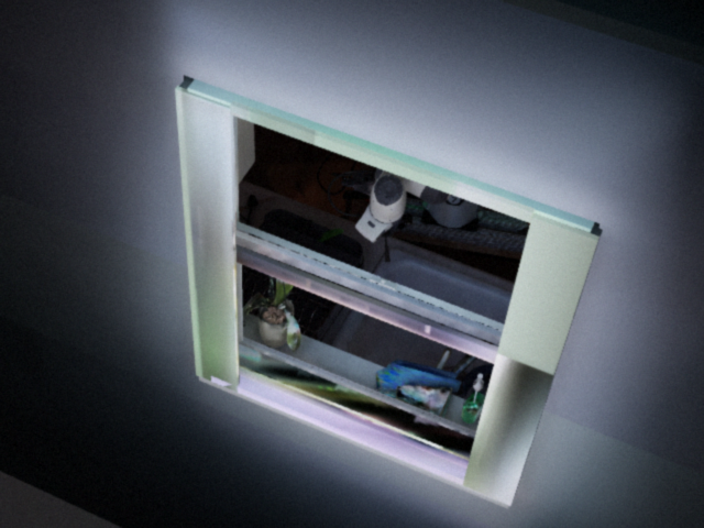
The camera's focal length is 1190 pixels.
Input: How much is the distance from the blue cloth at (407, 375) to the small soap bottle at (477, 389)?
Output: Somewhere around 0.22 meters.
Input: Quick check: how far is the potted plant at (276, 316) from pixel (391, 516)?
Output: My estimate is 0.61 meters.
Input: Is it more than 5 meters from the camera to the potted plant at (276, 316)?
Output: nope
